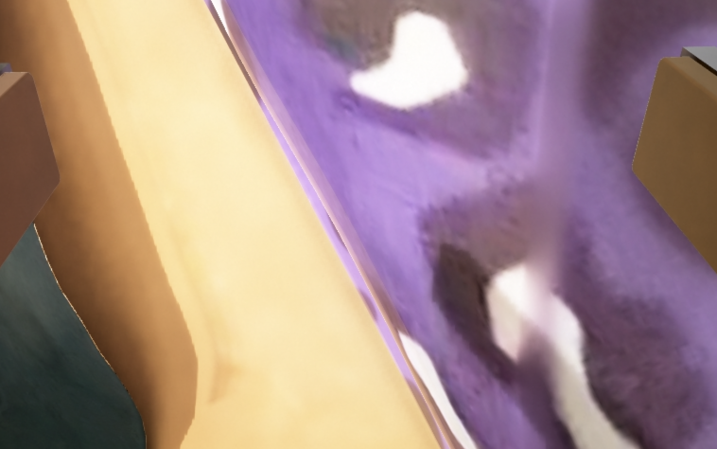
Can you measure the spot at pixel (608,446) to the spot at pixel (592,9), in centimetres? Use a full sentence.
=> The distance from the spot at pixel (608,446) to the spot at pixel (592,9) is 11 cm.
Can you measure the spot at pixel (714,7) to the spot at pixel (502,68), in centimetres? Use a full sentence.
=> The distance from the spot at pixel (714,7) to the spot at pixel (502,68) is 5 cm.
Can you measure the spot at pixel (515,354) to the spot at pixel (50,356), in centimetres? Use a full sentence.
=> The distance from the spot at pixel (515,354) to the spot at pixel (50,356) is 21 cm.
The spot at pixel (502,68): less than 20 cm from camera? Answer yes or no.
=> yes
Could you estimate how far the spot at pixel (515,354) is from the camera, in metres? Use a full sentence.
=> Measured from the camera, the spot at pixel (515,354) is 0.17 m away.
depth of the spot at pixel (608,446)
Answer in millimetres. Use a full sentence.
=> From the lens, the spot at pixel (608,446) is about 170 mm away.
